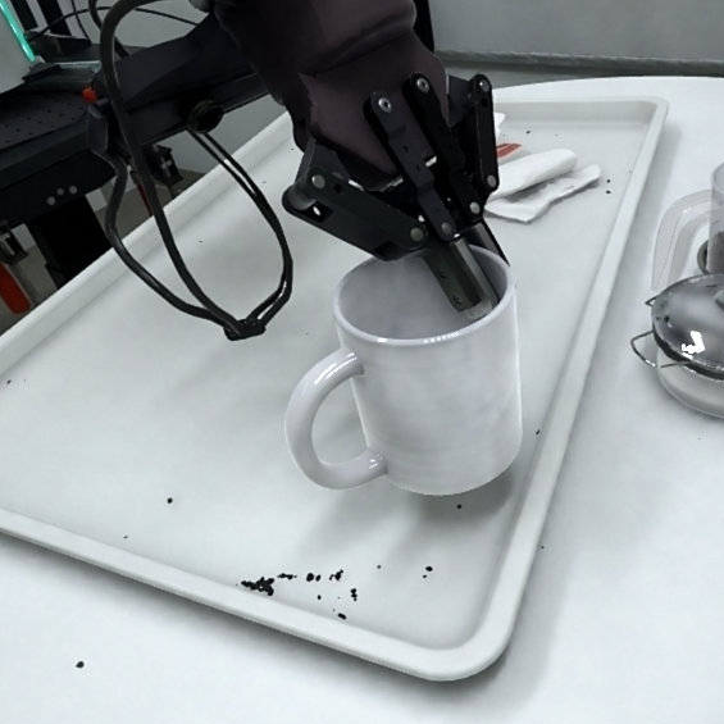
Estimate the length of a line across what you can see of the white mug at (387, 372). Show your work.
Real span ≈ 9.6 cm
Opposite edges: (303, 377), (518, 366)
Span in the image = √((518 − 303)² + (377 − 366)²) = 215 px
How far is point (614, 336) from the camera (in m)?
0.463
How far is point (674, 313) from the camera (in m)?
0.395
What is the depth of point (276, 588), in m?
0.343
